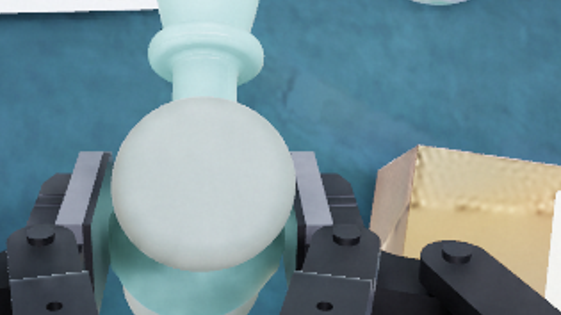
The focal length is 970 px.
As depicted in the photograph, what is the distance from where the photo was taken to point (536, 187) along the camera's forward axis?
0.307 m

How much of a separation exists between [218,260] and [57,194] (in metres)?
0.043

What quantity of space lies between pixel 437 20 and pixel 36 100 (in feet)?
0.507

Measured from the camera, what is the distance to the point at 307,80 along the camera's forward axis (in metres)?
0.365

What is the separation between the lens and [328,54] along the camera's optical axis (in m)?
0.367

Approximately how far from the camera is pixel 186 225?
0.561ft

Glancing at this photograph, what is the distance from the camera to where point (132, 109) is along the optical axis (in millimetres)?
358

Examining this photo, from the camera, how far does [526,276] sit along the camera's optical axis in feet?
0.993

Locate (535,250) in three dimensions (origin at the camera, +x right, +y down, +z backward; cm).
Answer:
(7.8, 2.8, -30.4)

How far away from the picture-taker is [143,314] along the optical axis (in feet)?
0.750

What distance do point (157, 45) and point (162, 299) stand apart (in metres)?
0.059

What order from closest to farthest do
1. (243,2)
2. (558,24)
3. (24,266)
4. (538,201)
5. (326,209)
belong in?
(24,266)
(326,209)
(243,2)
(538,201)
(558,24)

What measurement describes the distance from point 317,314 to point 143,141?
0.053 metres

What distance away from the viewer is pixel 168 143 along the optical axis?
17.6 centimetres

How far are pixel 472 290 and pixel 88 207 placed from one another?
0.237 feet

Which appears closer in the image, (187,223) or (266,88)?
(187,223)

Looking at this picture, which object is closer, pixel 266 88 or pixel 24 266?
pixel 24 266

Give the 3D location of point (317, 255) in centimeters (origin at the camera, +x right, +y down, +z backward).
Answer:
(0.6, 1.7, -16.6)

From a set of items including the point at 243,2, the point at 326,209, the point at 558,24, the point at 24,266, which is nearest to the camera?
the point at 24,266

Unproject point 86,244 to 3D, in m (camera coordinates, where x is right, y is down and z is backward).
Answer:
(-0.036, 0.016, -0.177)

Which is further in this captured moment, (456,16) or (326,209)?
(456,16)

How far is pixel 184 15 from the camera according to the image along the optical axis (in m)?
0.220
